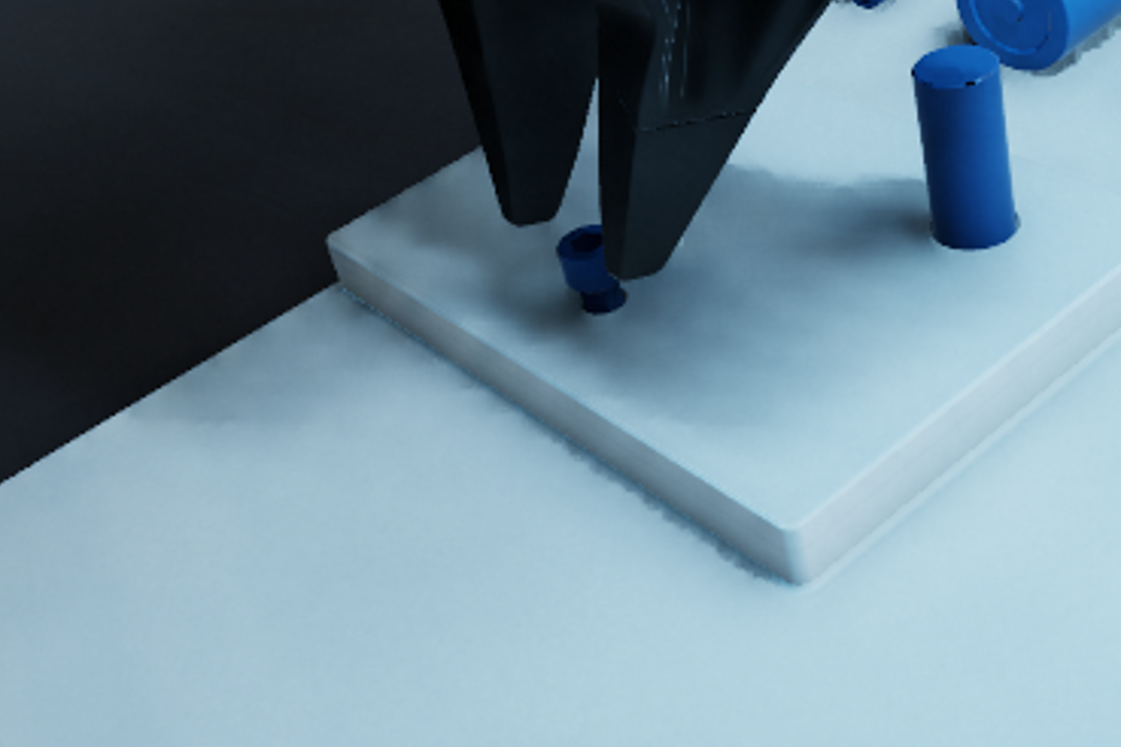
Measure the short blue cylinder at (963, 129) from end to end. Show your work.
Real size: about 3.9 cm
Endpoints: (952, 46), (980, 248)
Size in pixels = sqrt((980 - 952)^2 + (248 - 46)^2) = 204 px
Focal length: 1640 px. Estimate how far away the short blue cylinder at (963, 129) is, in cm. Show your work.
Depth = focal length * real size / size in pixels = 1640 * 3.9 / 204 = 31.4 cm
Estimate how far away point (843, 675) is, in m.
0.250
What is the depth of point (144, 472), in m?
0.333
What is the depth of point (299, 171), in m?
0.443
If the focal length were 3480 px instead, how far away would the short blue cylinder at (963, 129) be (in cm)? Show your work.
Depth = focal length * real size / size in pixels = 3480 * 3.9 / 204 = 66.5 cm
